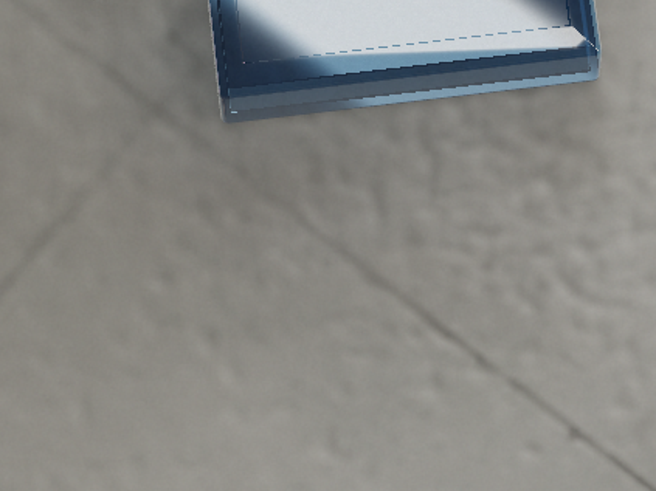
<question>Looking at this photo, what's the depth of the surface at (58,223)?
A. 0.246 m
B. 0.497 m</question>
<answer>B</answer>
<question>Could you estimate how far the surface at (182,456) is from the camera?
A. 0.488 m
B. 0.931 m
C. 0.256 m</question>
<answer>A</answer>
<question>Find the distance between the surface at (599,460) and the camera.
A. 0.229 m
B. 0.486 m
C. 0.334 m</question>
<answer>B</answer>
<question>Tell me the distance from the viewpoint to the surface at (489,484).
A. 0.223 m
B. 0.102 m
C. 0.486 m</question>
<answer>C</answer>
